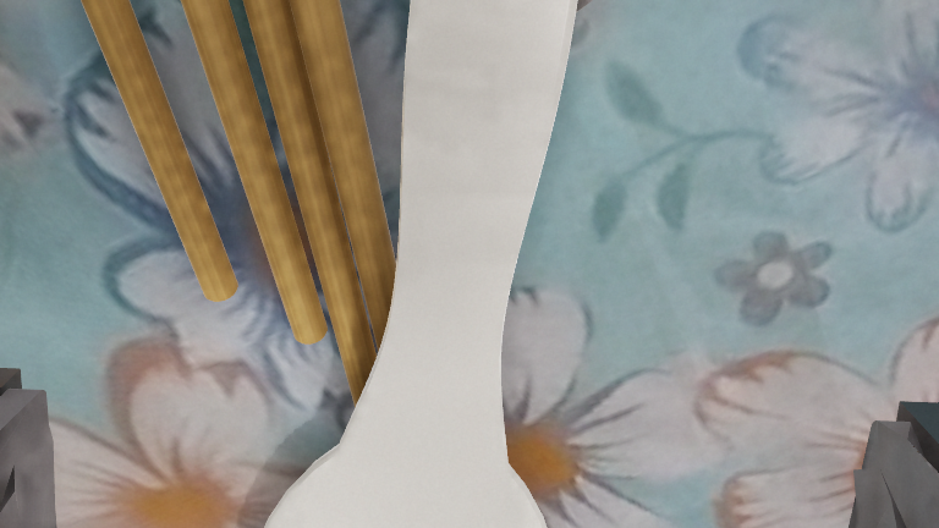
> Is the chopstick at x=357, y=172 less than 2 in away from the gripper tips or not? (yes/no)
no
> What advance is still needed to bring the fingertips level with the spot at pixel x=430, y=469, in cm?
10.7 cm
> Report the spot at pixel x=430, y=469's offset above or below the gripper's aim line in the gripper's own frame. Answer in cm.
5.2 cm down
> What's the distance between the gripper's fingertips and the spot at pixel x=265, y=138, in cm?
10.2 cm
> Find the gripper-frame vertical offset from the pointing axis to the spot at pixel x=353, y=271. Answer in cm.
1.7 cm down
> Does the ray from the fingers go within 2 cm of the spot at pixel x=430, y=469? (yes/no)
no
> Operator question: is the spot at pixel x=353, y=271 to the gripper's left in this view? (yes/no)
yes
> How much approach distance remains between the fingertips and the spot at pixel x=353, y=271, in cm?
10.4 cm
